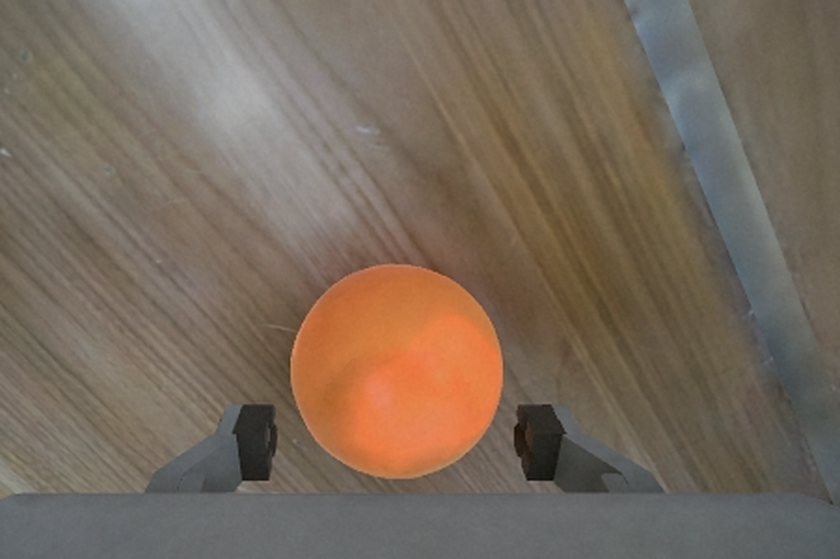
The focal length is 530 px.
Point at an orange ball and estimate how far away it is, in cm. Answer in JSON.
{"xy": [392, 368], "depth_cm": 15.7}
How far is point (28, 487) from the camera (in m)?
0.273
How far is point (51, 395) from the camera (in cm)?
24.9
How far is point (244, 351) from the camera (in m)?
0.238
